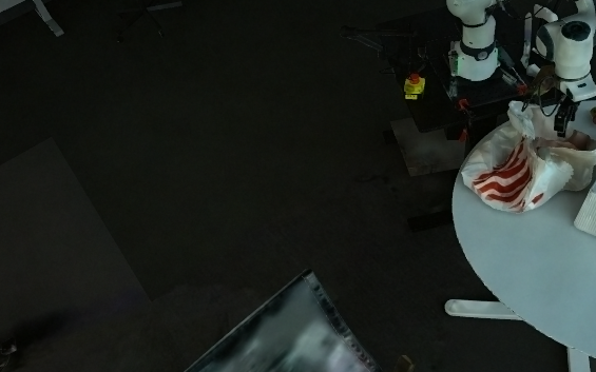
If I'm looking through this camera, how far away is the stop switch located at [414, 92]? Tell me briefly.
About 2.04 metres.
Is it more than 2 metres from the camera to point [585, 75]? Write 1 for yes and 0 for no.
0
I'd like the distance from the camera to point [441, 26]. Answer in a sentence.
Point [441, 26] sits about 2.34 metres away.
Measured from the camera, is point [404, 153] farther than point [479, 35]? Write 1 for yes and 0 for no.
1
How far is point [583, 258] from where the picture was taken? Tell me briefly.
Somewhere near 1.51 metres.
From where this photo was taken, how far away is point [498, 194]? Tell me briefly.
Depth: 1.63 metres.
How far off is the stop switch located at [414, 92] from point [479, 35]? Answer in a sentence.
They're about 0.31 metres apart.
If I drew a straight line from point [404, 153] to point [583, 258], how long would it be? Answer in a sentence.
It comes to 1.32 metres.
